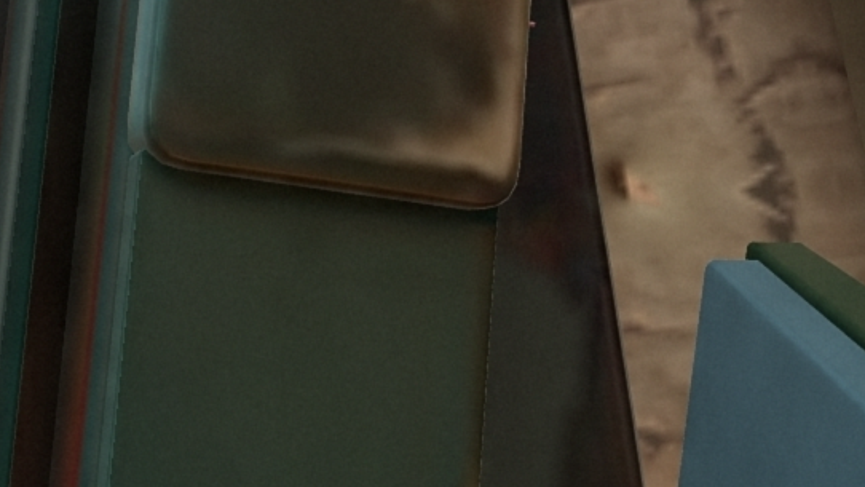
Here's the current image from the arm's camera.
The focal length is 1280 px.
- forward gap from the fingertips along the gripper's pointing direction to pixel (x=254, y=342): 0.056 meters
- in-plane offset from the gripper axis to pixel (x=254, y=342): left: 0.004 meters, down: 0.017 meters
